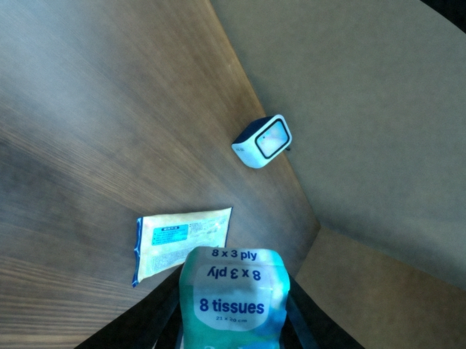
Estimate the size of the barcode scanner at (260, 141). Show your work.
Actual span ≈ 13.6 cm
Opposite edges: (240, 158), (285, 120)
Apparent span = √((285 − 240)² + (158 − 120)²) = 59 px
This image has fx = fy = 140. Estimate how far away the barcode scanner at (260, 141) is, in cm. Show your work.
Distance from the camera = focal length × actual span ÷ apparent span = 140 × 13.6 ÷ 59 = 32.3 cm
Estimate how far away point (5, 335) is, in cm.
20.3
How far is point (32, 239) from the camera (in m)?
0.200
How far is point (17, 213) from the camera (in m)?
0.188
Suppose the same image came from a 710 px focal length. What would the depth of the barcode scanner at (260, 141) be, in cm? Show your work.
Distance from the camera = focal length × actual span ÷ apparent span = 710 × 13.6 ÷ 59 = 163.7 cm
